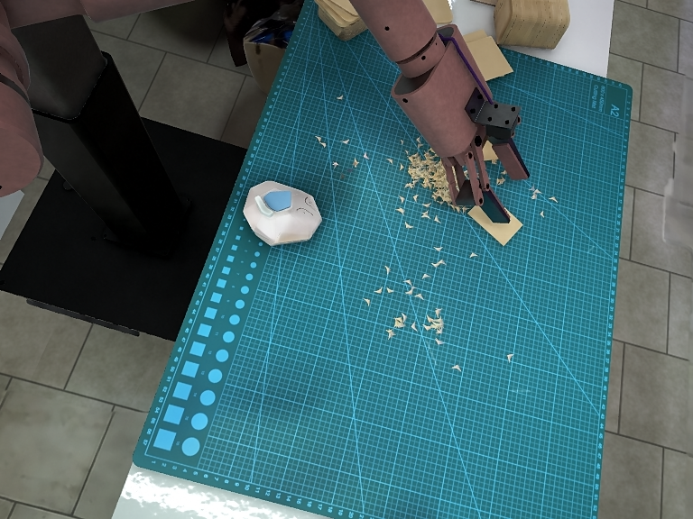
Q: distance camera the spot at pixel 388,344
(Unit: inches) Digits only.
A: 21.0
Q: what depth is the whitish faceted block located at 292,218 at
(Unit: inches) Digits only.
A: 20.8
Q: please estimate depth for the spot at pixel 424,321
(Unit: inches) Digits only.
A: 21.5
Q: Tell me how much more distant the spot at pixel 41,259 is than the spot at pixel 318,295. (Unit: inches) Digits only.
A: 28.5
